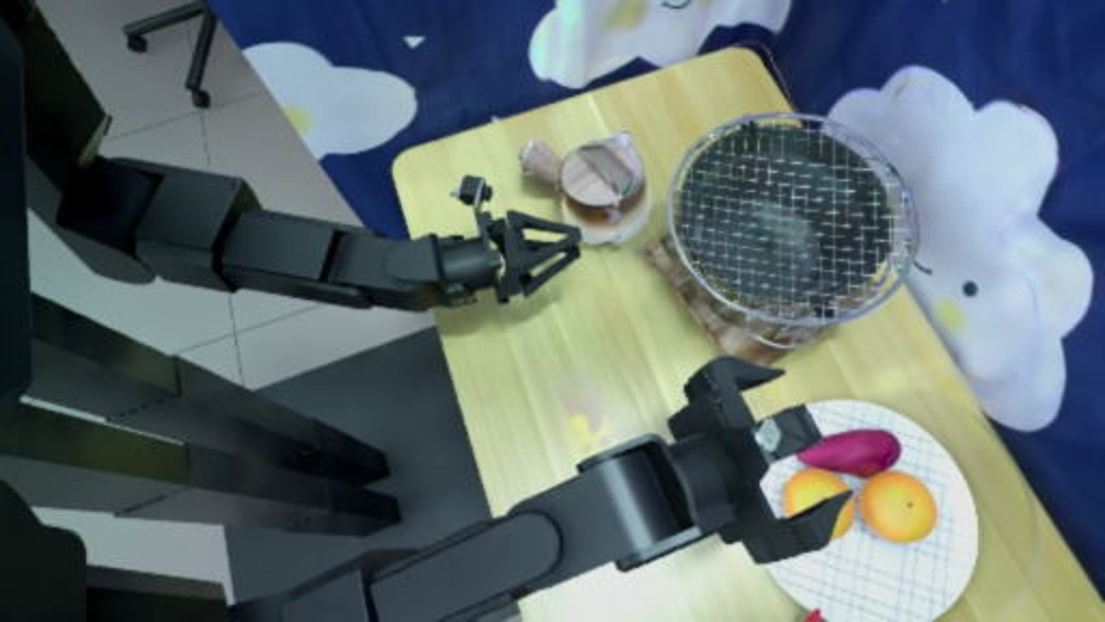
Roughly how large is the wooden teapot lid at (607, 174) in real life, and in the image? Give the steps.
True span ≈ 9.7 cm
Edges: (559, 174), (638, 174)
Span in the image = 638 − 559 = 79 px
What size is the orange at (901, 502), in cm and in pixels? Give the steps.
True span ≈ 7.1 cm
Edges: (874, 530), (921, 484)
Span in the image = √((921 − 874)² + (530 − 484)²) = 66 px
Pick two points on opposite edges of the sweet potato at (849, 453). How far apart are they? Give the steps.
True span ≈ 4.9 cm
Edges: (849, 430), (849, 474)
Span in the image = 474 − 430 = 44 px
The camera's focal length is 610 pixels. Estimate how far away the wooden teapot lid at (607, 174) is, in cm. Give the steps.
Depth = focal length × true span ÷ span in the image = 610 × 9.7 ÷ 79 = 74.9 cm
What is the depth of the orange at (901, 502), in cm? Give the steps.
Depth = focal length × true span ÷ span in the image = 610 × 7.1 ÷ 66 = 65.6 cm
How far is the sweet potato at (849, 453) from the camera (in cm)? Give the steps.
Depth = focal length × true span ÷ span in the image = 610 × 4.9 ÷ 44 = 67.9 cm
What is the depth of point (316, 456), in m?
0.931
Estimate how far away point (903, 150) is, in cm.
74.6
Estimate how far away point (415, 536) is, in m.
1.179
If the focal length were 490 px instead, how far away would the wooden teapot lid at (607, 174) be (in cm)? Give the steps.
Depth = focal length × true span ÷ span in the image = 490 × 9.7 ÷ 79 = 60.2 cm
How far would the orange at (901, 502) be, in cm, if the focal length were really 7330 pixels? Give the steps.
Depth = focal length × true span ÷ span in the image = 7330 × 7.1 ÷ 66 = 788.5 cm
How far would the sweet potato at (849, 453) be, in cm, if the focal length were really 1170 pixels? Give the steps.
Depth = focal length × true span ÷ span in the image = 1170 × 4.9 ÷ 44 = 130.3 cm
